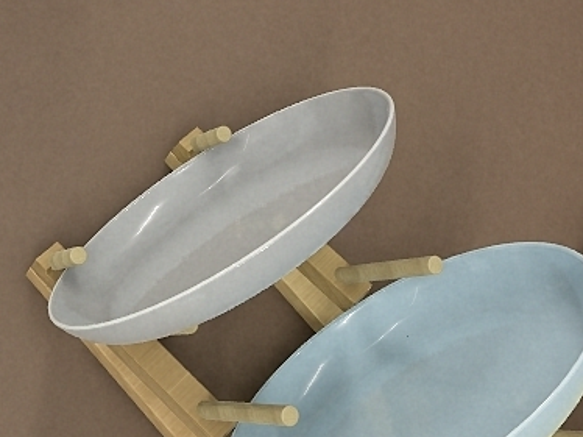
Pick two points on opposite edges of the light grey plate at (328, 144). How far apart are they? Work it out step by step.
Real size ≈ 17.6 cm
Opposite edges: (65, 332), (395, 112)
Apparent size = sqrt((395 - 65)^2 + (332 - 112)^2) = 397 px
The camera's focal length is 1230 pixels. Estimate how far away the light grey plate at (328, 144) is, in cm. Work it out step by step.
Distance from the camera = focal length * real size / apparent size = 1230 * 17.6 / 397 = 54.5 cm
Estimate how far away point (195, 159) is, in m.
0.64
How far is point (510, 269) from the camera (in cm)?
57.2
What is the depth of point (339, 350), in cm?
60.6
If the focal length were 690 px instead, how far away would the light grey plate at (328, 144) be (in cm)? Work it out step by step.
Distance from the camera = focal length * real size / apparent size = 690 * 17.6 / 397 = 30.6 cm
